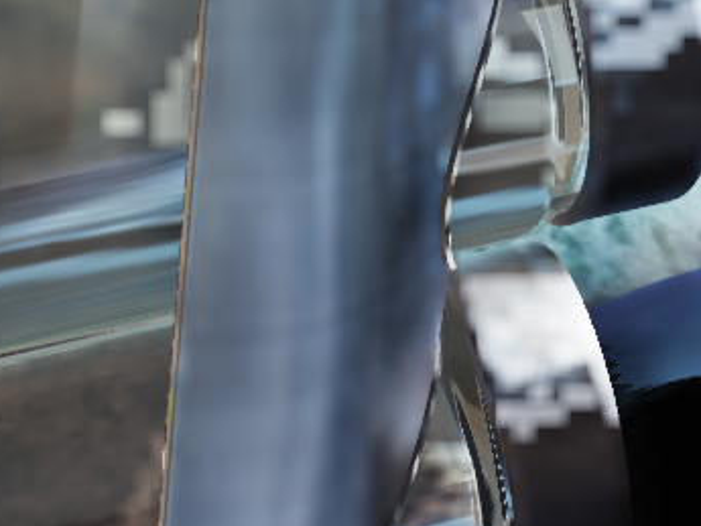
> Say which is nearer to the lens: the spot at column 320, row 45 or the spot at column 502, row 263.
the spot at column 320, row 45
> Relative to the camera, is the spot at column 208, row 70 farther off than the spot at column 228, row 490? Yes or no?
no
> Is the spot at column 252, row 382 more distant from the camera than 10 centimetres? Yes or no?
yes
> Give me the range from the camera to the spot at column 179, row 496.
~29.0 centimetres
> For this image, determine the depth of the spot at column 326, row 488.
~29.9 centimetres
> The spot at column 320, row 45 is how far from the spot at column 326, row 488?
~6.4 centimetres
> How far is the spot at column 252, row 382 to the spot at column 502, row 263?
~6.2 centimetres
